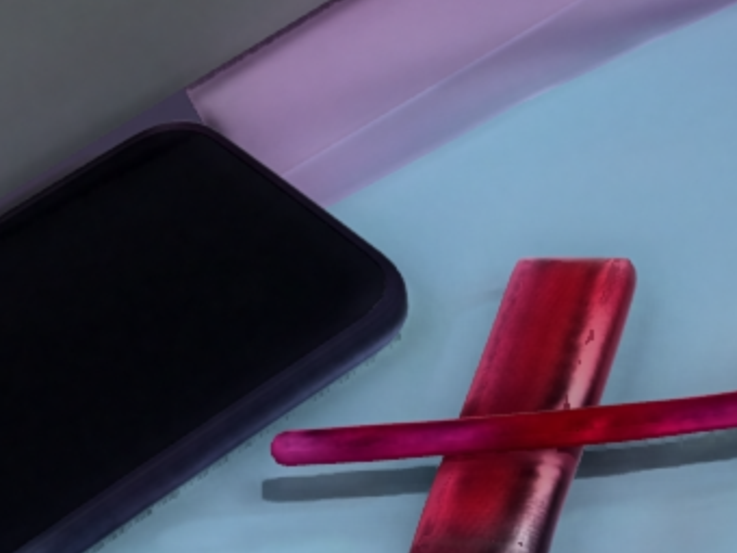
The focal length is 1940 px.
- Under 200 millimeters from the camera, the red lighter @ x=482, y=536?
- nope
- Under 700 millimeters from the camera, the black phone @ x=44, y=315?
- yep
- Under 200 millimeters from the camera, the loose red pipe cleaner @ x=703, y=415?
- nope
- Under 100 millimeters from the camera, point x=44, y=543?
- nope
